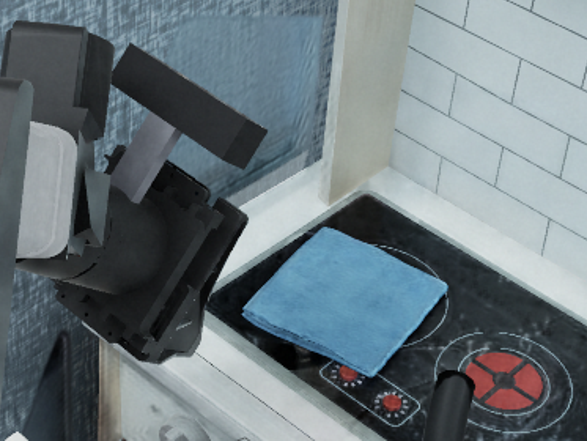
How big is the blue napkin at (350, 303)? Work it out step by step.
Real size ≈ 10.4 cm
Opposite edges: (280, 268), (410, 333)
Size in the image = sqrt((410 - 280)^2 + (333 - 268)^2) = 145 px
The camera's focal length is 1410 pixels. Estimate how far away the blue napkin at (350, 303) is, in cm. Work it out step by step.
Distance from the camera = focal length * real size / size in the image = 1410 * 10.4 / 145 = 101.1 cm
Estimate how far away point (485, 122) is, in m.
1.016
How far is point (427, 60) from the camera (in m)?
1.030
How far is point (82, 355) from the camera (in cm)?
113.6
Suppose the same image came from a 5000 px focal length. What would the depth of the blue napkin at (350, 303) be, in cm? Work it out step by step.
Distance from the camera = focal length * real size / size in the image = 5000 * 10.4 / 145 = 358.6 cm
